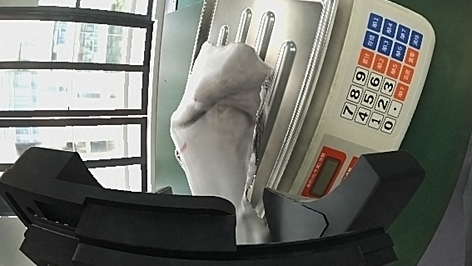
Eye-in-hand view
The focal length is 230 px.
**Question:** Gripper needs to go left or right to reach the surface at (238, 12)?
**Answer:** right

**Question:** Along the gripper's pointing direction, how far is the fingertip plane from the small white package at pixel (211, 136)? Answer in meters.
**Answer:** 0.079

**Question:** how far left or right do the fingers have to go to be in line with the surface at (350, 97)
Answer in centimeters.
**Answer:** right 12.3

